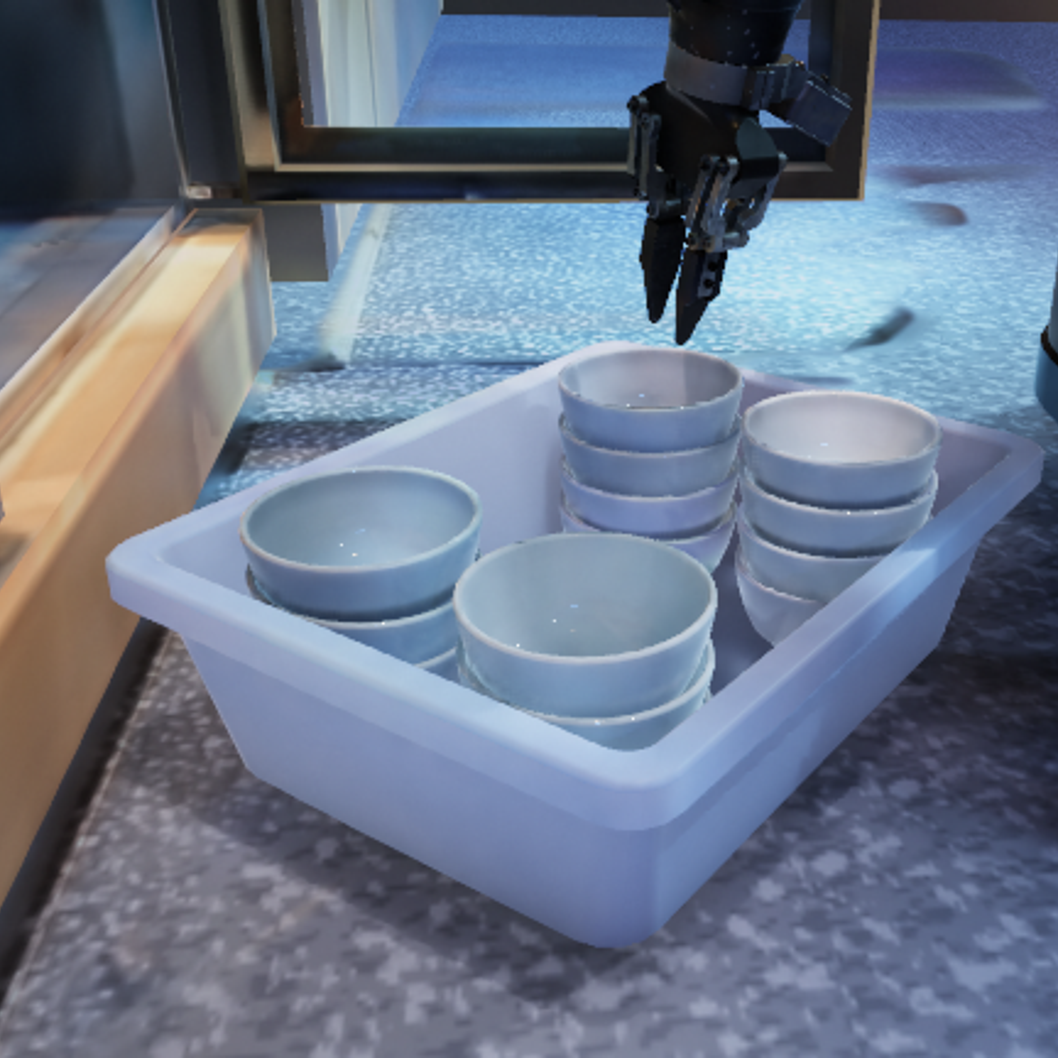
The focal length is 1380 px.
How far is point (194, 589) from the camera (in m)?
0.613
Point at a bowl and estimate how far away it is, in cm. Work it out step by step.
Pixel: (672, 380)
Opposite edges: (560, 400), (739, 400)
Size in the image = 739 - 560 = 179 px
Actual size ≈ 10.5 cm
Depth = focal length · actual size / size in the image = 1380 · 10.5 / 179 = 80.9 cm
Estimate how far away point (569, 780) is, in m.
0.503
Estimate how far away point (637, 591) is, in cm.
64.1
